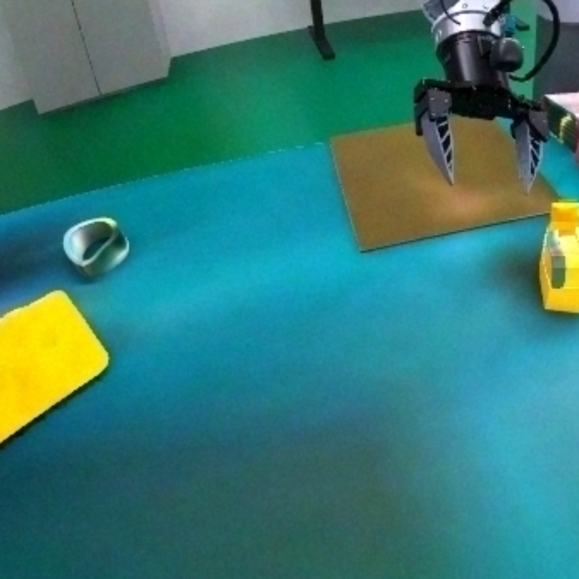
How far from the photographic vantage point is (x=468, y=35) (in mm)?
518

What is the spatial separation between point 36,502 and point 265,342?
0.35 meters

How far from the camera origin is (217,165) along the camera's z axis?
42.12 inches

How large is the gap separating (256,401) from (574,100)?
75.4 cm

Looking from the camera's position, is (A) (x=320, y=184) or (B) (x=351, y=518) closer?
(B) (x=351, y=518)

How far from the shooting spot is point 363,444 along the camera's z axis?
23.48 inches

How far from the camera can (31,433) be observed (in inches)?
27.21

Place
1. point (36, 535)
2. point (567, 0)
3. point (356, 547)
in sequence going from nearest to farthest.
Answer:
point (356, 547) → point (36, 535) → point (567, 0)

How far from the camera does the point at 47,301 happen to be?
0.84 meters

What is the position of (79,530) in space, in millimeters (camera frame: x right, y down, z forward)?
(-244, 266, 582)

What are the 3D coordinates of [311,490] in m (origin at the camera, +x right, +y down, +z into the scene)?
(0.017, 0.207, 0.570)

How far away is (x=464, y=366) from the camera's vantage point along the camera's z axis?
638 millimetres

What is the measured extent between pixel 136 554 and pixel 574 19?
3.899 ft

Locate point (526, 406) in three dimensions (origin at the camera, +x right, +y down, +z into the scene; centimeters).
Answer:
(25.5, 13.2, 58.1)

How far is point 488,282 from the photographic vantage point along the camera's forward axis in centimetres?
72.4

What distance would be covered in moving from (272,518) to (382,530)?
11.2cm

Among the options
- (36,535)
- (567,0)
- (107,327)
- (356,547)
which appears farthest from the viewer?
(567,0)

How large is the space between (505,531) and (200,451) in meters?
0.34

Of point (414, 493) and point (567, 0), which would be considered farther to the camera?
point (567, 0)

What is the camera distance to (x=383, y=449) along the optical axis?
0.59m

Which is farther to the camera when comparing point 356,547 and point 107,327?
point 107,327

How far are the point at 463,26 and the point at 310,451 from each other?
1.555 feet

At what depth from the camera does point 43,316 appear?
80.5cm
